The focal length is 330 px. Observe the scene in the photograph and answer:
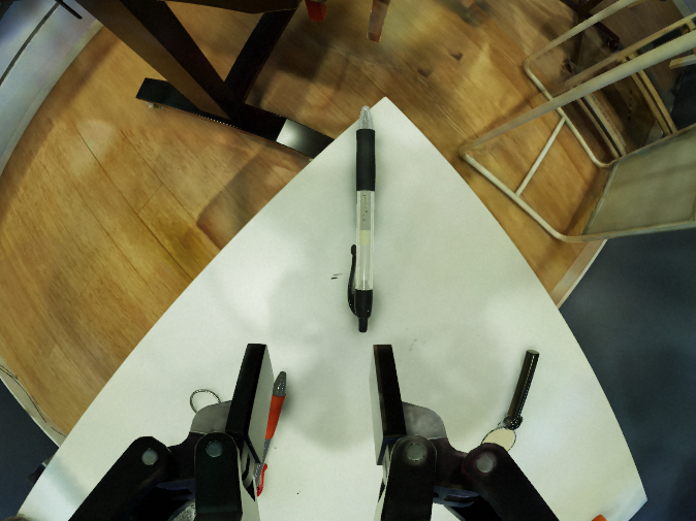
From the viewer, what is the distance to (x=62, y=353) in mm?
911

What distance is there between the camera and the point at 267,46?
0.721 meters

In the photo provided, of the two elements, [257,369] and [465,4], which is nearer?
[257,369]

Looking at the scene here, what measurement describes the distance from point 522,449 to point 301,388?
8.28 inches

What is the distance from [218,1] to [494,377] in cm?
37.8

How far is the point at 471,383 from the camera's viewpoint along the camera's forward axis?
221 millimetres

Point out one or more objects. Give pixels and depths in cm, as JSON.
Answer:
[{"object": "black pen", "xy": [367, 144], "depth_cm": 18.8}]

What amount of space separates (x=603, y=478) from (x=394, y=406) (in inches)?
16.61

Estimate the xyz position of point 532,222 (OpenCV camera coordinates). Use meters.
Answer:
(0.622, -0.124, 0.973)

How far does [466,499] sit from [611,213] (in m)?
1.058

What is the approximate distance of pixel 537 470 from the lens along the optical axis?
0.786 ft

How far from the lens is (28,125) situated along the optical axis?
802 mm

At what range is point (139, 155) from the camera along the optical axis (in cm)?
86.7

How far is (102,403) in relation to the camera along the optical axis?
0.205 metres

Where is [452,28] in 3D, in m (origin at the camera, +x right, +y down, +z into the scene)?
(0.374, -0.800, 0.888)

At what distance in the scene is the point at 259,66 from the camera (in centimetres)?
73.0

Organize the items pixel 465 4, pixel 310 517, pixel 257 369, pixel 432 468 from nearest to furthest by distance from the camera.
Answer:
1. pixel 432 468
2. pixel 257 369
3. pixel 310 517
4. pixel 465 4

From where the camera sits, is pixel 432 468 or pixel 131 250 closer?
pixel 432 468
